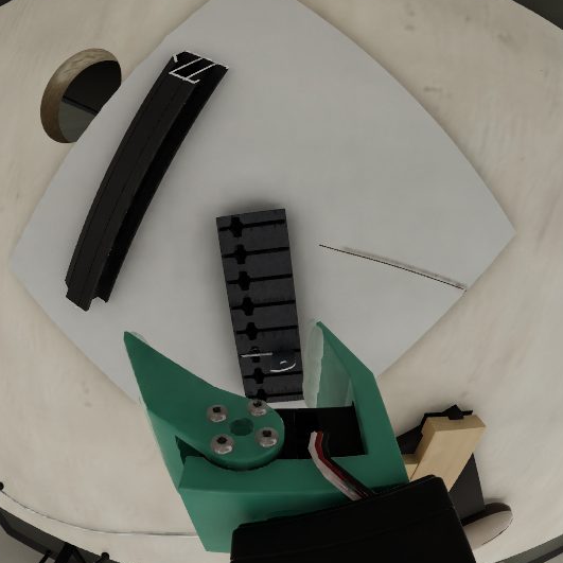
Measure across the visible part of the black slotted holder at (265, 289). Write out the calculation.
True size ≈ 3.7 cm
Edge pixels: (230, 312), (295, 303)
Size in the image = √((295 − 230)² + (312 − 303)²) = 66 px
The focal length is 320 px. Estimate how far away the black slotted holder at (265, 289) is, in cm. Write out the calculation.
Distance = focal length × true size / size in the image = 320 × 3.7 / 66 = 17.9 cm
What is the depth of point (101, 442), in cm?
25.2
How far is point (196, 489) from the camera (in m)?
0.054
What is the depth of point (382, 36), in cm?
16.1
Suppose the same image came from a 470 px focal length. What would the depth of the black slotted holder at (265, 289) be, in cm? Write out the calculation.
Distance = focal length × true size / size in the image = 470 × 3.7 / 66 = 26.3 cm
